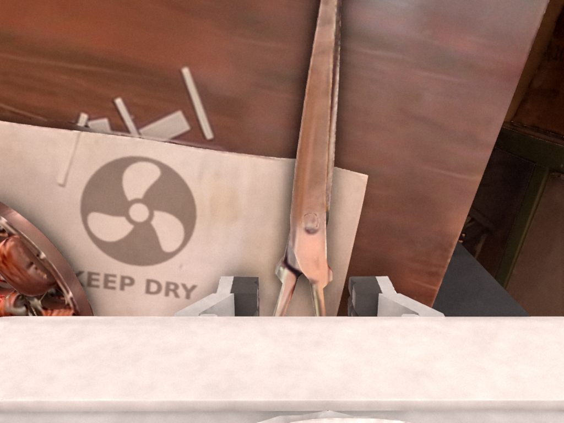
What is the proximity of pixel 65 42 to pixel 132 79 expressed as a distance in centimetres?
2.5

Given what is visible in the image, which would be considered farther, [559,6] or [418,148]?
[559,6]

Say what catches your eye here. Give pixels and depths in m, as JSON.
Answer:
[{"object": "metal scissors", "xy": [313, 208], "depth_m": 0.180}]

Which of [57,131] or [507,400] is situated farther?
[57,131]

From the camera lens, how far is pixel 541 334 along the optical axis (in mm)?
131

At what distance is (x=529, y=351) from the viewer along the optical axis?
0.124 m

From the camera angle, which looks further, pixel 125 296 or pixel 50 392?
pixel 125 296

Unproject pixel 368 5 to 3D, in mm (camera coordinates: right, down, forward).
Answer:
(29, -70, 169)

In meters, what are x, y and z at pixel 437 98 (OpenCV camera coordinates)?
(0.056, -0.041, 0.178)

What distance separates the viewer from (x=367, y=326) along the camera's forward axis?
0.135 meters

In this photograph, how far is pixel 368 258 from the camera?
19.7cm

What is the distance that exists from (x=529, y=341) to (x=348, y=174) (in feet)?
0.274

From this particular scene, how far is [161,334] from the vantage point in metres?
0.132

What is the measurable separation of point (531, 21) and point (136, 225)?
0.158 metres

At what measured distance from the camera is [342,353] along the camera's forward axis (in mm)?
124

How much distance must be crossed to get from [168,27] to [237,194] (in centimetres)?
6.3

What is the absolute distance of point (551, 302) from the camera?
0.718 meters

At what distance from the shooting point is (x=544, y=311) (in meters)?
0.729
